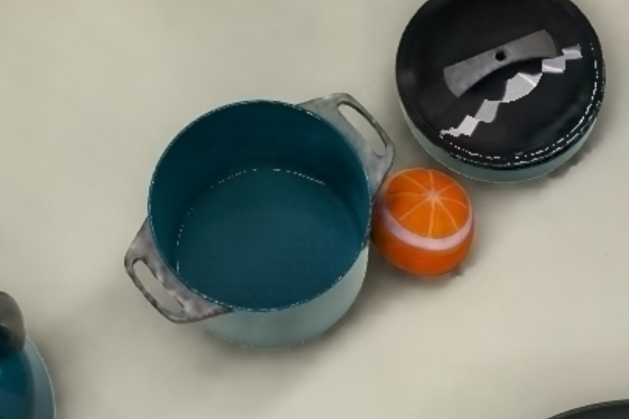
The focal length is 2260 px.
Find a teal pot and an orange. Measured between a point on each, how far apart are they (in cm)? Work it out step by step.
Teal pot: pixel (267, 236), depth ≈ 121.6 cm
Orange: pixel (410, 210), depth ≈ 117.4 cm
Gap across the image ≈ 7.7 cm
Depth gap = 121.6 - 117.4 = 4.2 cm
Total distance = sqrt(gap across the image^2 + depth gap^2) = sqrt(7.7^2 + 4.2^2) = 8.8 cm
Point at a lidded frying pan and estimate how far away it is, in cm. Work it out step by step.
Location: (531, 59)
Edge pixels: (394, 71), (605, 71)
Size in pixels = 605 - 394 = 211 px
Actual size ≈ 11.4 cm
Distance from the camera = focal length * actual size / size in pixels = 2260 * 11.4 / 211 = 122.1 cm
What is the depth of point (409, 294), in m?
1.21
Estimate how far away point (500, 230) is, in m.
1.22
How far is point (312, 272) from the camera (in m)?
1.21
